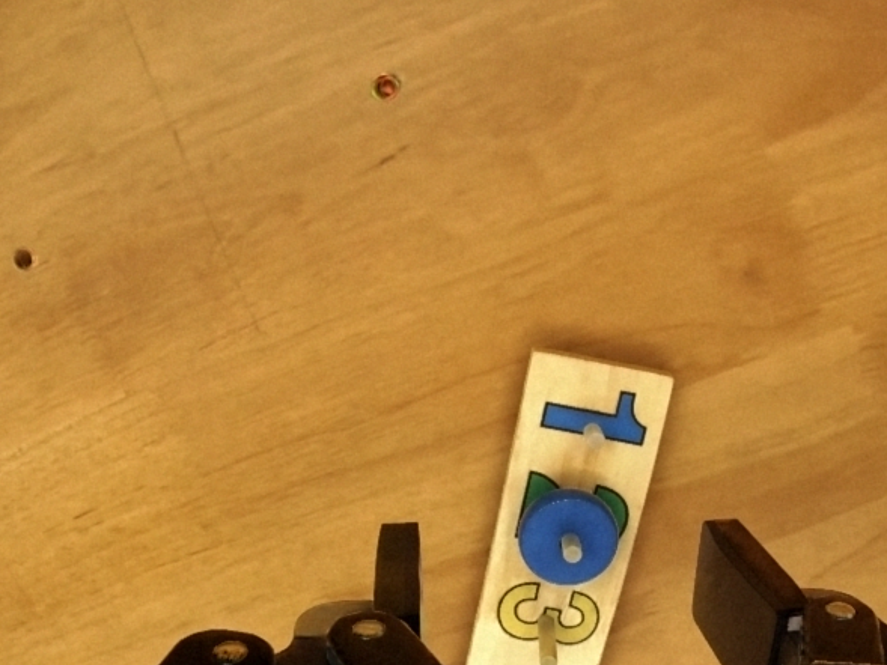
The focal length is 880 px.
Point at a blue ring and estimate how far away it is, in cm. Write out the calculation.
Position in the image: (595, 519)
Edges: (518, 536), (618, 536)
Size in the image = 618 - 518 = 100 px
Physical size ≈ 3.8 cm
Distance from the camera = focal length × physical size / size in the image = 880 × 3.8 / 100 = 33.4 cm
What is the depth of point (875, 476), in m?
0.336
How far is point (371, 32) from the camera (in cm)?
29.2
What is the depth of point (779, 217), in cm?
30.6
